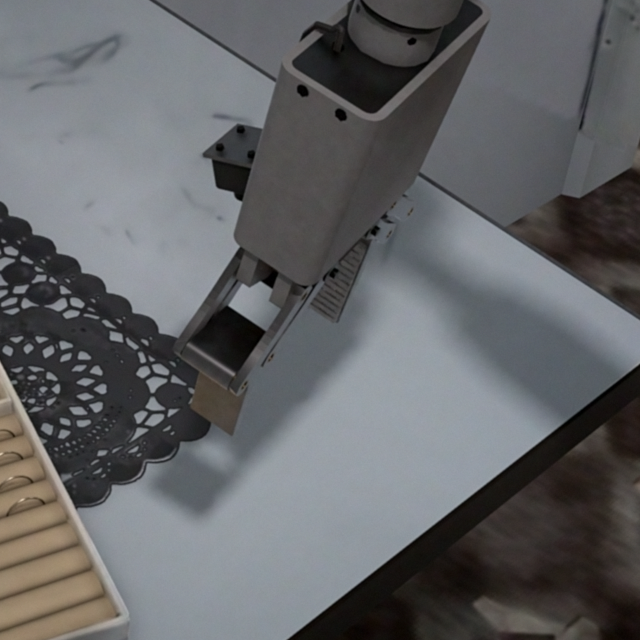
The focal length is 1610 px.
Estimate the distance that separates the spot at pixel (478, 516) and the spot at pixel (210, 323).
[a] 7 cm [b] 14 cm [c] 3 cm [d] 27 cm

[d]

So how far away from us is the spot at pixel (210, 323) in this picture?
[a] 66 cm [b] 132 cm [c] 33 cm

[a]

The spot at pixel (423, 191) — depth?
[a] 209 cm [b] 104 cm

[b]

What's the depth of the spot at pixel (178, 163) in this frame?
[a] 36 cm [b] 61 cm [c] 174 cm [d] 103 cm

[d]

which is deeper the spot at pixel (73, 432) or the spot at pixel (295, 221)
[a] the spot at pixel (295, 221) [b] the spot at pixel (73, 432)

[b]

